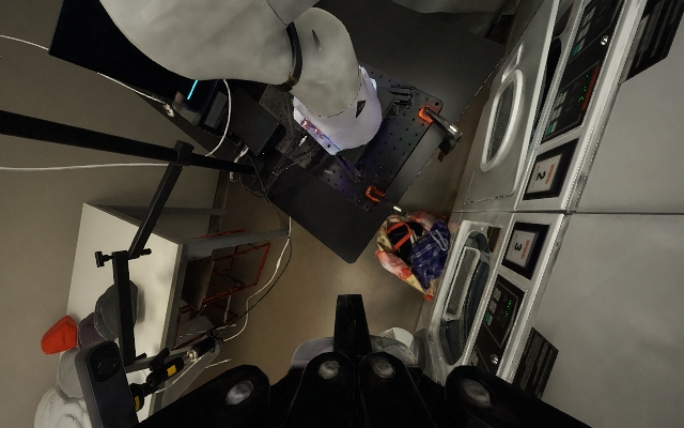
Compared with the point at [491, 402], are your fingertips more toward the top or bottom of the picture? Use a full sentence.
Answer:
The fingertips are closer to the top edge than the point at [491, 402].
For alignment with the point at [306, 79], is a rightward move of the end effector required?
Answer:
no
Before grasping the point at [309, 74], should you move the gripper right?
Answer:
no
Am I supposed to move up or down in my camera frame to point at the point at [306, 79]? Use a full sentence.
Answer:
In the camera picture, the vertical way to aim at the point at [306, 79] is up.
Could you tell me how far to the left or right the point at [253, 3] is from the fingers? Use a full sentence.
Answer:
Measured left/right from the fingertips, the point at [253, 3] sits 72 mm left.
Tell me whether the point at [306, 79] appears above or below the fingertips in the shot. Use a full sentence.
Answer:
The point at [306, 79] appears above the fingertips in the shot.
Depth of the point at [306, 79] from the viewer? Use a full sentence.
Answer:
The camera is separated from the point at [306, 79] by 253 mm.
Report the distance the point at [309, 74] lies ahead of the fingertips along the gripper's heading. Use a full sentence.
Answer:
Only counting the approach direction, the point at [309, 74] is forward of the fingertip plane by 172 mm.
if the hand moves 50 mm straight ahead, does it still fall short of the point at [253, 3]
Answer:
yes
